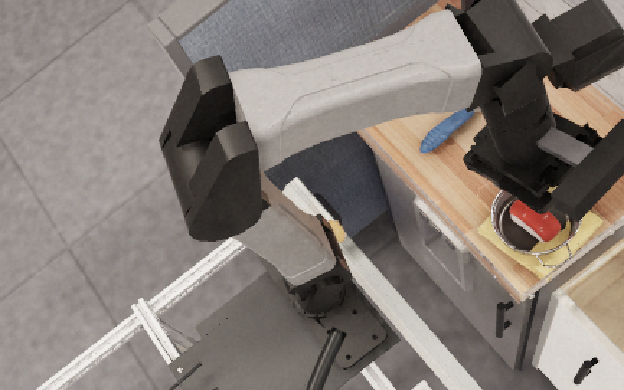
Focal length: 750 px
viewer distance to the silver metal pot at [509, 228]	92.7 centimetres
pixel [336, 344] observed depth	55.0 centimetres
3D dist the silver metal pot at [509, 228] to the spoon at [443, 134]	15.1 centimetres
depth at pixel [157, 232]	172.9 centimetres
